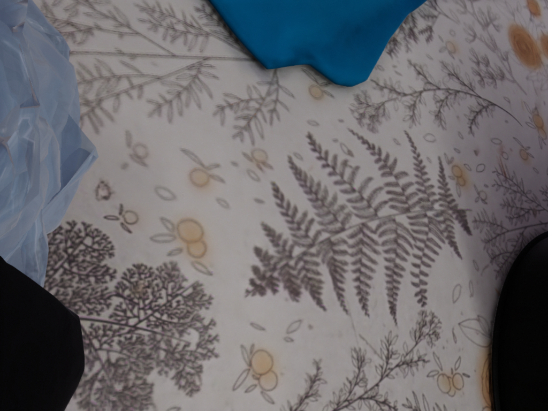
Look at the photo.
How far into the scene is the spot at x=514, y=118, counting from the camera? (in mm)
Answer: about 379 mm
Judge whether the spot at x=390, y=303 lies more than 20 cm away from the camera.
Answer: yep
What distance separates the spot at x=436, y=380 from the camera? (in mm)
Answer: about 265 mm
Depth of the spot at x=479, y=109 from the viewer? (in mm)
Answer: about 358 mm
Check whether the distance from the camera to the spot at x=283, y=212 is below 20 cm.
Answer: nope
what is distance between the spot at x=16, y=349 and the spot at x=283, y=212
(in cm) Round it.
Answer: about 18 cm
